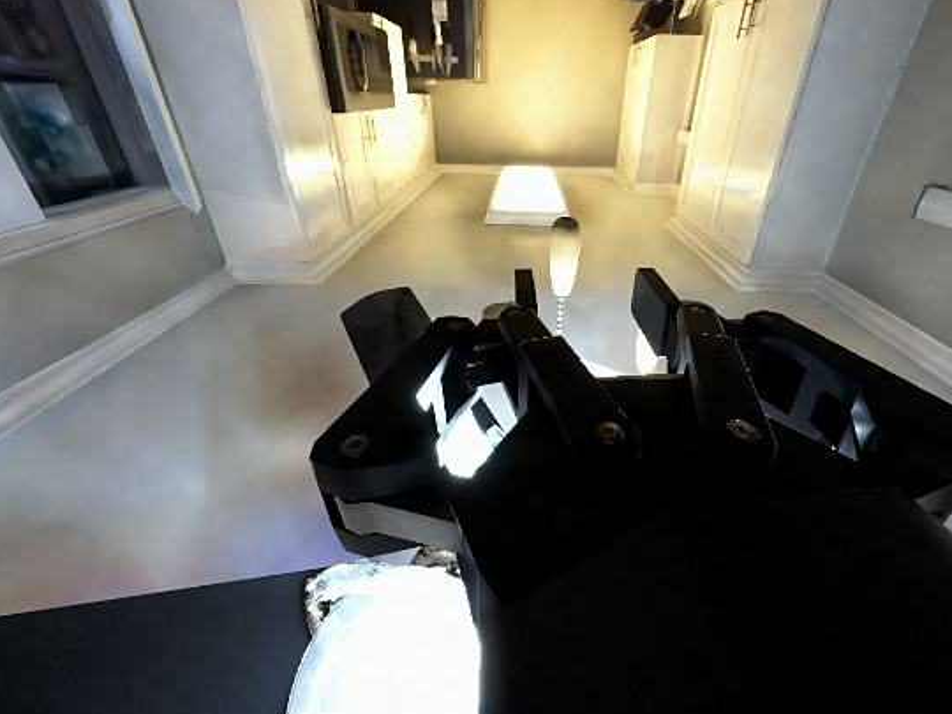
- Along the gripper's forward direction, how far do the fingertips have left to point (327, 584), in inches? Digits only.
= 1.9
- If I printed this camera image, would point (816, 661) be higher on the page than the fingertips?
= no
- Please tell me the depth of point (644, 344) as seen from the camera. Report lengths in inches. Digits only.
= 9.7
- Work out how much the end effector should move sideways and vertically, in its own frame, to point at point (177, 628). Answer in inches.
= left by 12.1 and down by 12.1
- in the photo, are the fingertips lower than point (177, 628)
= no
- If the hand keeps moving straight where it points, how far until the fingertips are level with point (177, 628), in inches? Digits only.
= 0.9
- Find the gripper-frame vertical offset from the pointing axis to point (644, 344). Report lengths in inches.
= down by 2.5
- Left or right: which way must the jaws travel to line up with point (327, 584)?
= left
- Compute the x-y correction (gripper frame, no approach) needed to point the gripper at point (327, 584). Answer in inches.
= left by 7.8 and down by 12.0
